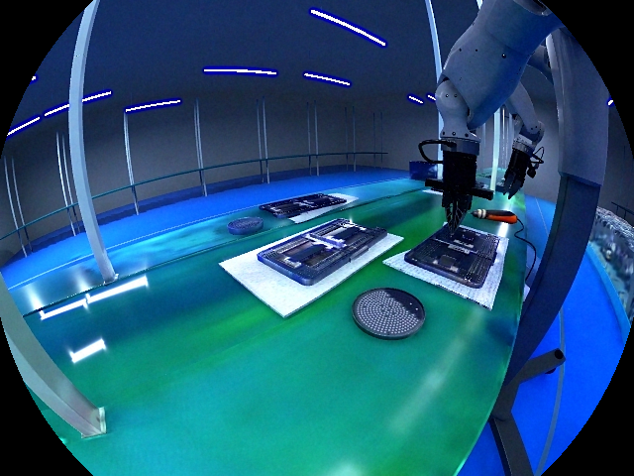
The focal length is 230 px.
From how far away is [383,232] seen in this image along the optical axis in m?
0.52

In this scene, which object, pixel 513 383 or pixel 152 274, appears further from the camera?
pixel 513 383

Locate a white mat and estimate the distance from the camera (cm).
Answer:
(246, 268), 40.3 cm

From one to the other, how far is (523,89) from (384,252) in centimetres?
67.0

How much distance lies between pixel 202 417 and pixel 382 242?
455 millimetres

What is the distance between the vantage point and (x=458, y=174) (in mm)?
331

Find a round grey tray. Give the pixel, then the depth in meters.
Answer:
(370, 316), 0.270 meters

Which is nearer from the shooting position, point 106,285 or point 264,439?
point 264,439

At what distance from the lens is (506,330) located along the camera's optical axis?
210 mm

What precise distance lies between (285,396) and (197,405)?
0.09 meters

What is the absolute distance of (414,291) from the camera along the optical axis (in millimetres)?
321

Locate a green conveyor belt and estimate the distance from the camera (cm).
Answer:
(97, 333), 21.2 cm

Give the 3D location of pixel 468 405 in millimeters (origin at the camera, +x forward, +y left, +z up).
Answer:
(139, -145, -160)

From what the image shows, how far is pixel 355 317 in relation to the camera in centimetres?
26.8

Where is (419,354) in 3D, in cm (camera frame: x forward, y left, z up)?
(21.1, -11.5, -13.1)

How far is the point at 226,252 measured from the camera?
480 mm

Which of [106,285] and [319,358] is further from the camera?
[106,285]

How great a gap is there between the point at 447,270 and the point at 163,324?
465mm

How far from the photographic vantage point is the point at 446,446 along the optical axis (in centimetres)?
10.7

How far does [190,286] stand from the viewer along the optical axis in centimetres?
35.5
